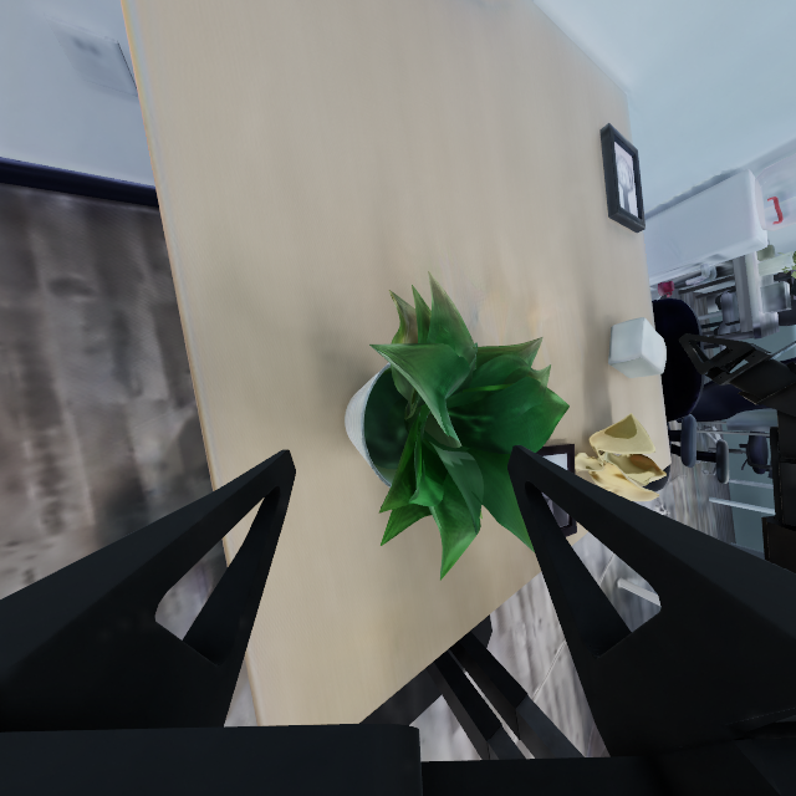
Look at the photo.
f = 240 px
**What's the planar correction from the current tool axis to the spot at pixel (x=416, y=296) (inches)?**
0.4 in to the right; 2.2 in up

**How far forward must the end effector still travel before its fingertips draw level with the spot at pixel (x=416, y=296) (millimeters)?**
79 mm

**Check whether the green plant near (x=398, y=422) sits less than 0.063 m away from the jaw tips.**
no

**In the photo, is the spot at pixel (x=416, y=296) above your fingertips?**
yes

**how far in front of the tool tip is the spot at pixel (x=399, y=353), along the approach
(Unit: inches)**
1.1 in

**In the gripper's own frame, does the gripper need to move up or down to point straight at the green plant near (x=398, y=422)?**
down

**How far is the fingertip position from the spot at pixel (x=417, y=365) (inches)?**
1.8 in

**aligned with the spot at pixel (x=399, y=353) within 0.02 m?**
no

